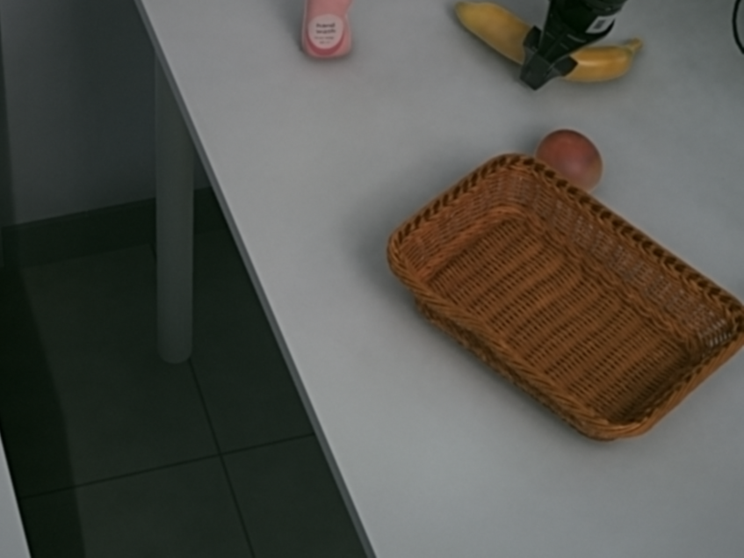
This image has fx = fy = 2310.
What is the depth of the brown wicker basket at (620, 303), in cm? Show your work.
True span ≈ 29.4 cm
Edges: (431, 200), (692, 390)
Span in pixels = √((692 - 431)² + (390 - 200)²) = 323 px
Depth = focal length × true span / span in pixels = 2310 × 29.4 / 323 = 210.3 cm
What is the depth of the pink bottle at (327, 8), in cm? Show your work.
True span ≈ 4.3 cm
Edges: (304, 7), (348, 9)
Span in pixels = √((348 - 304)² + (9 - 7)²) = 44 px
Depth = focal length × true span / span in pixels = 2310 × 4.3 / 44 = 225.8 cm
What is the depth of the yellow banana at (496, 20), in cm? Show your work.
True span ≈ 3.7 cm
Edges: (484, 40), (504, 8)
Span in pixels = √((504 - 484)² + (40 - 8)²) = 38 px
Depth = focal length × true span / span in pixels = 2310 × 3.7 / 38 = 224.9 cm
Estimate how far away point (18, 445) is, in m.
2.872
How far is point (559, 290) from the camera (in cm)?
208.6
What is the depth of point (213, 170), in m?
2.194
